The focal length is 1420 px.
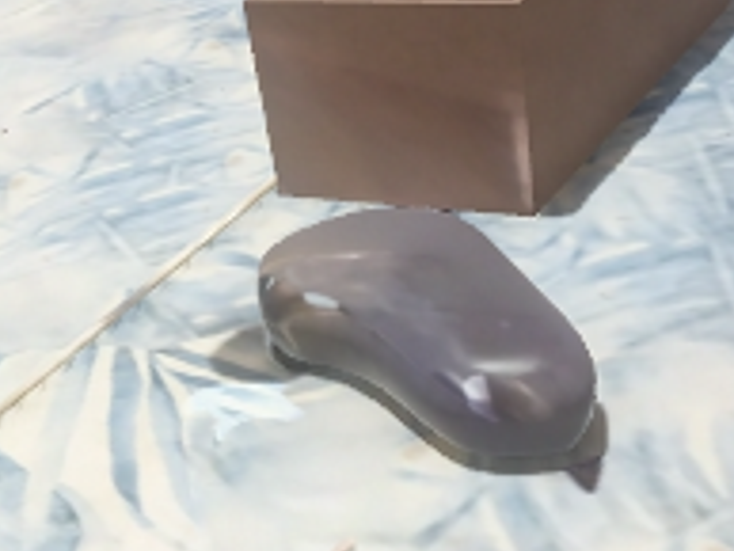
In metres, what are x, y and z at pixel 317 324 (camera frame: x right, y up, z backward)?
(-0.016, -0.015, -0.442)

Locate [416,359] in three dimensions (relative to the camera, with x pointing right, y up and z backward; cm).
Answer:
(1.3, -2.4, -41.3)

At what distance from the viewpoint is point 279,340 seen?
0.454 metres

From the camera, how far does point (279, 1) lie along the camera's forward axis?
49.6 cm

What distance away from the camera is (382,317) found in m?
0.428

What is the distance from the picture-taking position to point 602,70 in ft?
1.747

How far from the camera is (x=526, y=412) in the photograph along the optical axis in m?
0.398

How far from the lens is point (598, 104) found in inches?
21.12

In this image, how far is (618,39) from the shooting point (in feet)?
1.764

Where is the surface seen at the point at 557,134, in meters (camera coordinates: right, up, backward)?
(0.063, 0.048, -0.513)

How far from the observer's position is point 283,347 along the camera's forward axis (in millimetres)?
457

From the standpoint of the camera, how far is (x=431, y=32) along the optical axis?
0.483 meters
